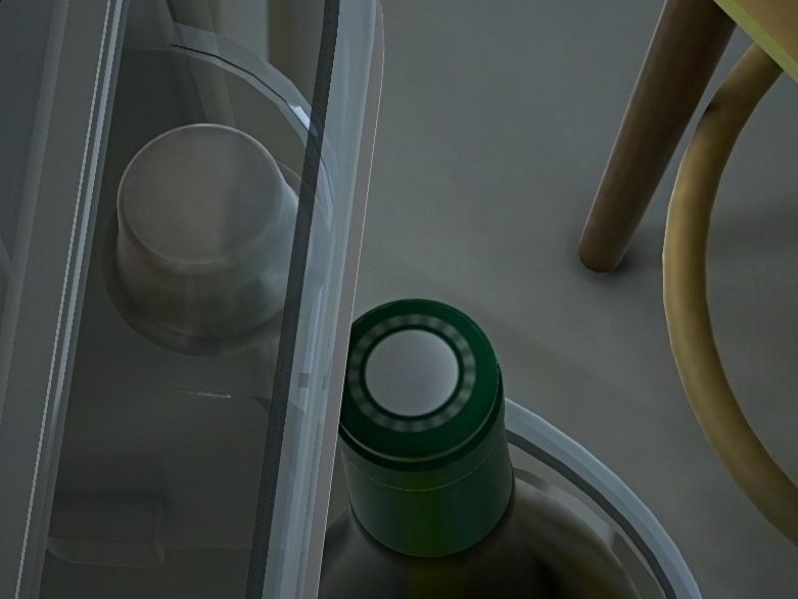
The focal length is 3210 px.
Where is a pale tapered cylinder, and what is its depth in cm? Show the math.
Pixel: (206, 205)
Edges: (182, 353), (213, 123)
Apparent size = √((213 - 182)² + (353 - 123)²) = 232 px
Actual size ≈ 3.9 cm
Depth = focal length · actual size / apparent size = 3210 · 3.9 / 232 = 54.0 cm
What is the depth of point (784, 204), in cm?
153.8
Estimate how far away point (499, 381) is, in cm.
50.9
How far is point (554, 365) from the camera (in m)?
1.508
